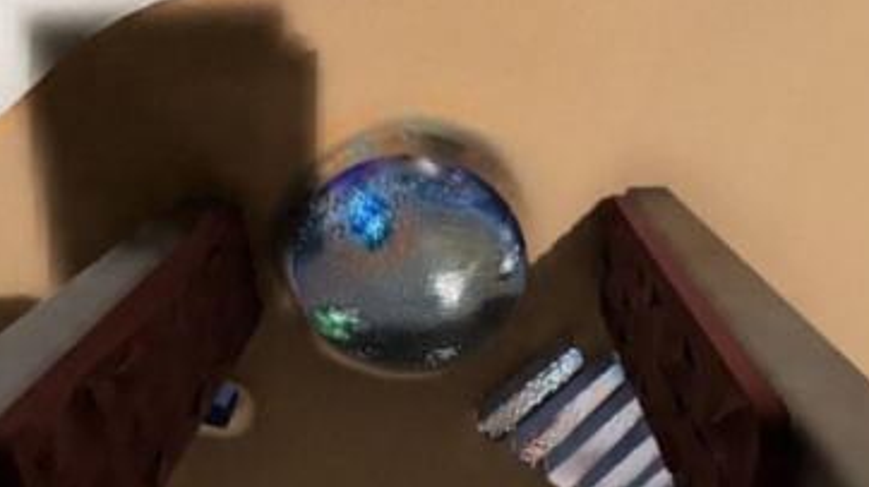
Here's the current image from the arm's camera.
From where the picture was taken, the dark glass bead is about 6.4 centimeters away.
